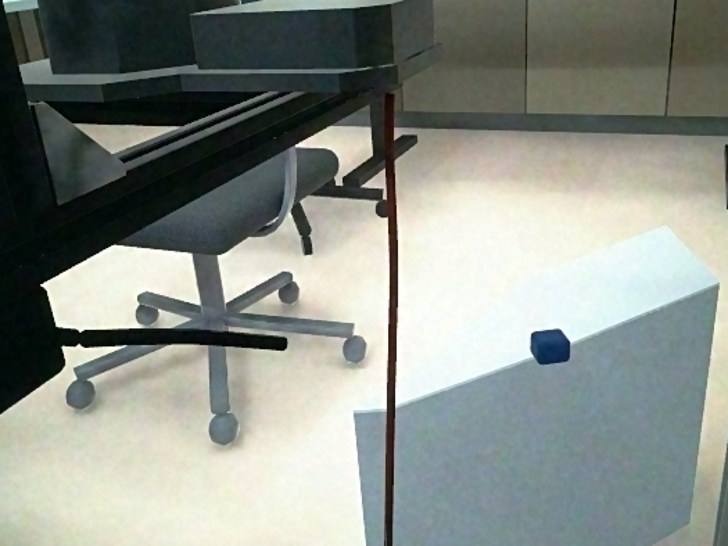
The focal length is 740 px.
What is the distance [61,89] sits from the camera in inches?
13.42

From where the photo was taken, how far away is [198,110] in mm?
365

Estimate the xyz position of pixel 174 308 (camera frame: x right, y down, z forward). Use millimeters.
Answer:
(-433, 80, 1695)

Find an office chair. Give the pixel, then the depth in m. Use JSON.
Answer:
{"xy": [273, 187], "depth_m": 1.361}

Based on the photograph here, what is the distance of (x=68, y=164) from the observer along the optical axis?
0.202m

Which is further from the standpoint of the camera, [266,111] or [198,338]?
[266,111]

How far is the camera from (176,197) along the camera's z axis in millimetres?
246

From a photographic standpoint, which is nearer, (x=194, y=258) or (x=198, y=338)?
(x=198, y=338)

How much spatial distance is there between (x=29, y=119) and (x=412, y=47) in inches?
7.80

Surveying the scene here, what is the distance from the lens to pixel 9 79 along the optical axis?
0.596ft

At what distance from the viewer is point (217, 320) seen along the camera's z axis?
62.28 inches

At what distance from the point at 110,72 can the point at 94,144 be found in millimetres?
166

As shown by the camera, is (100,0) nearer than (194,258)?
Yes

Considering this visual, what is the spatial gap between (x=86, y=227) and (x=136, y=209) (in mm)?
17

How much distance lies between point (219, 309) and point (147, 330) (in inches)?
54.52

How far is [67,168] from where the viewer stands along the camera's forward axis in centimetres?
20.1

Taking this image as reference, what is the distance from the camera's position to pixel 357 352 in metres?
1.578

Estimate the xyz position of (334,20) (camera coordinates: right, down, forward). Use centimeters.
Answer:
(-1.2, -10.7, 31.2)
